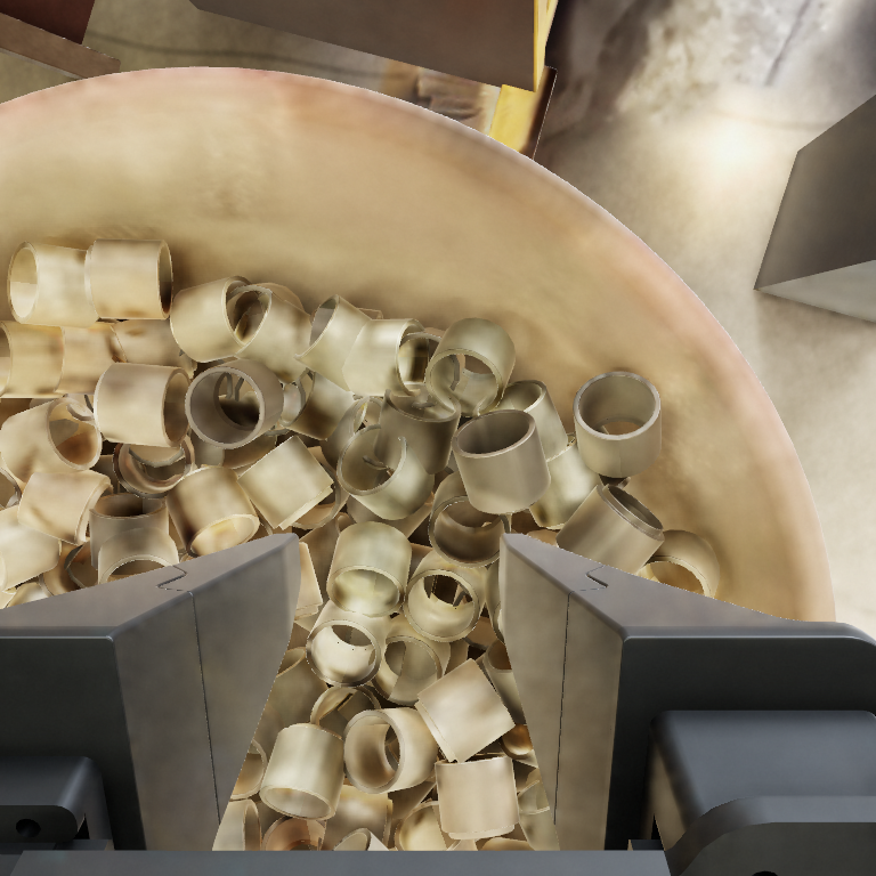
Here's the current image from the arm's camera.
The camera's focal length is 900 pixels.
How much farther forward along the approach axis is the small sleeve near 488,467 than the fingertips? 92 millimetres
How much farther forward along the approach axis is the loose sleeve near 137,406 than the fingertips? 119 millimetres
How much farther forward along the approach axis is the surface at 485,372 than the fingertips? 166 millimetres
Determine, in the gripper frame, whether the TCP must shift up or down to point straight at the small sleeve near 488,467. down
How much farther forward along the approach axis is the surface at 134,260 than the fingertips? 141 millimetres
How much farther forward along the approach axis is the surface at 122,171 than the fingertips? 141 millimetres
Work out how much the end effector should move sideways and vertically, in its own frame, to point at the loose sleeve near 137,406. left 87 millimetres, then down 15 millimetres
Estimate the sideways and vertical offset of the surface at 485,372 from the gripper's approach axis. right 24 millimetres, then down 18 millimetres
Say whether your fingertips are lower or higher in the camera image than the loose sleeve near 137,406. lower
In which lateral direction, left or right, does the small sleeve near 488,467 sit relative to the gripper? right
